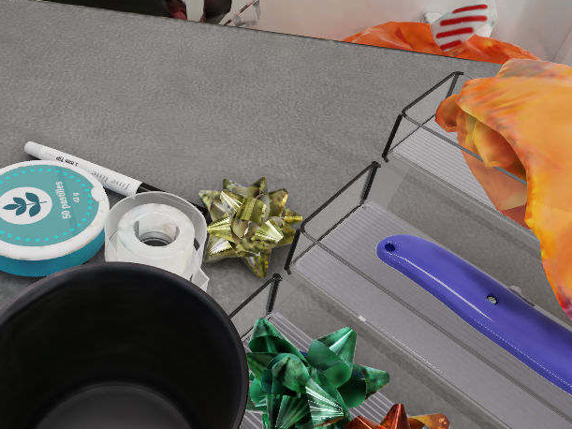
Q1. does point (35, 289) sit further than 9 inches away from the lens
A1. nope

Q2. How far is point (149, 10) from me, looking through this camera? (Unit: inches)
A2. approx. 42.9 inches

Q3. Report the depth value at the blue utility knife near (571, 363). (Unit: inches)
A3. approx. 11.1 inches

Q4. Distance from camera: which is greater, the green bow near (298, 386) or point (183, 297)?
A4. the green bow near (298, 386)

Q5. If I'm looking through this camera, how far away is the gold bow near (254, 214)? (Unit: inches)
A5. approx. 13.4 inches

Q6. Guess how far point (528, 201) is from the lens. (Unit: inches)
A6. approx. 10.4 inches

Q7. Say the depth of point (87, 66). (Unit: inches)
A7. approx. 18.3 inches

